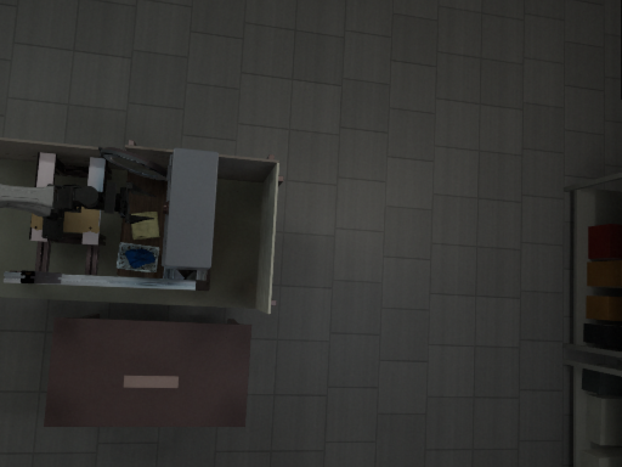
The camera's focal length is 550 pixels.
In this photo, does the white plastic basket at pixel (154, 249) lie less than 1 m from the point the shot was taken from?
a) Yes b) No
b
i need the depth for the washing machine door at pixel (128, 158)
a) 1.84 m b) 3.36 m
a
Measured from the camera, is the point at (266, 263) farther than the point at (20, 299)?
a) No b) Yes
a
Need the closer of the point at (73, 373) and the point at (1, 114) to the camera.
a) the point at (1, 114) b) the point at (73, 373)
b
